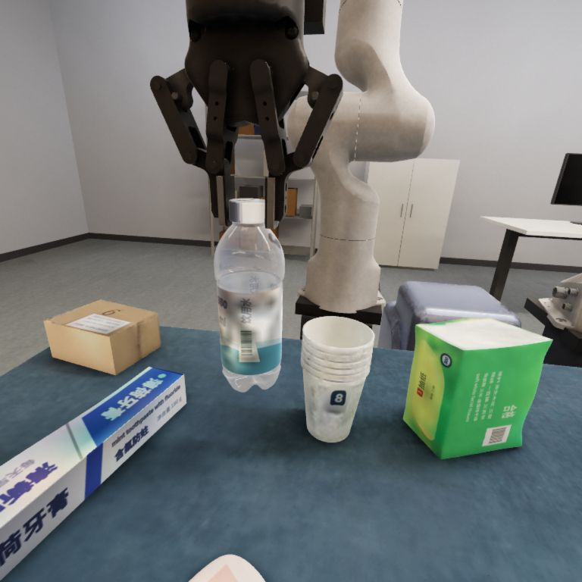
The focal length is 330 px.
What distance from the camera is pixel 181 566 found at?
23.7cm

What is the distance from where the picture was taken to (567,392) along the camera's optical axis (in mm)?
452

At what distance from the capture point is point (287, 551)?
249 mm

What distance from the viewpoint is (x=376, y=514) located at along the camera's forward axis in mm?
279

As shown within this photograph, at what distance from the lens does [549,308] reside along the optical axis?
26.87 inches

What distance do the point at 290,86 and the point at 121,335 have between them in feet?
1.243

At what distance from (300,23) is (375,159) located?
16.14 inches

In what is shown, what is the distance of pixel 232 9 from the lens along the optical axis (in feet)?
0.600

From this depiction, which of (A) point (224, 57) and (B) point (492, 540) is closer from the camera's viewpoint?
(A) point (224, 57)

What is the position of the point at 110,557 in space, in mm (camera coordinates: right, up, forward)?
(-133, -197, 240)

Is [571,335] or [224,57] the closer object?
[224,57]

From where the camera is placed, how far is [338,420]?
33.7 centimetres

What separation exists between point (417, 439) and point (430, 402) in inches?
2.10

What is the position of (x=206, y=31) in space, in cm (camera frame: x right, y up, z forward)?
(-5.4, 16.5, 20.7)

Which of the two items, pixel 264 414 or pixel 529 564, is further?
pixel 264 414

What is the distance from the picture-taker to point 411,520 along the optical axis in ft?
0.904

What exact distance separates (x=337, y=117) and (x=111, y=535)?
0.595 meters
